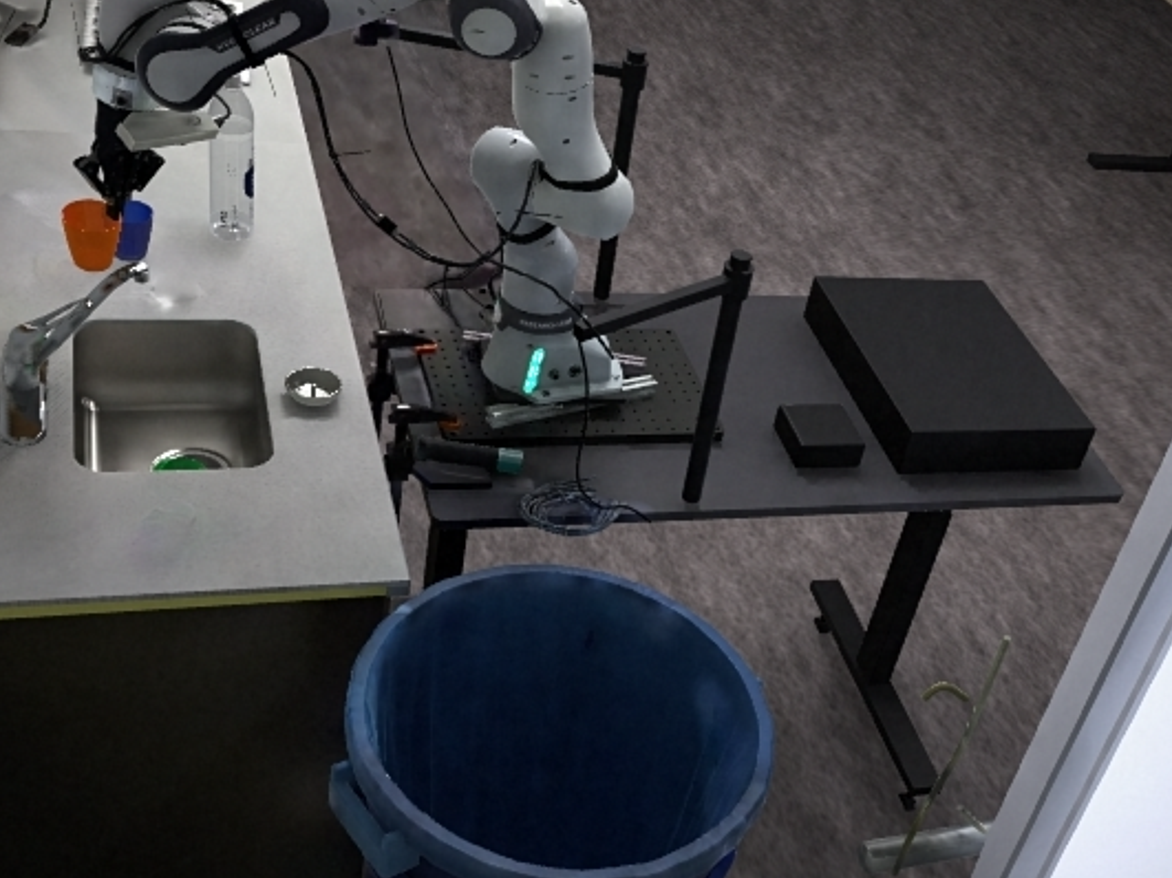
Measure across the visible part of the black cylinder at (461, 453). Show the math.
True size ≈ 15.7 cm
Edges: (417, 447), (522, 462)
Apparent size = sqrt((522 - 417)^2 + (462 - 447)^2) = 106 px
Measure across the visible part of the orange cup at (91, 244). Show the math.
True size ≈ 10.3 cm
Edges: (91, 198), (91, 271)
Apparent size = 271 - 198 = 73 px
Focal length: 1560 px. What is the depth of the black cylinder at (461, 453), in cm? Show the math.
Distance = focal length * true size / apparent size = 1560 * 15.7 / 106 = 231.1 cm
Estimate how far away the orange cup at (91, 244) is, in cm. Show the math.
Distance = focal length * true size / apparent size = 1560 * 10.3 / 73 = 220.1 cm
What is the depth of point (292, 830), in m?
2.436
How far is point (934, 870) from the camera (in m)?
3.095
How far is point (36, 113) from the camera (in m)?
2.840
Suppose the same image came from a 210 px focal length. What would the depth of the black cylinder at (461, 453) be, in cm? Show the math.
Distance = focal length * true size / apparent size = 210 * 15.7 / 106 = 31.1 cm
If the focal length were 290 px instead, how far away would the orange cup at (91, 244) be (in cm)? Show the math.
Distance = focal length * true size / apparent size = 290 * 10.3 / 73 = 40.9 cm
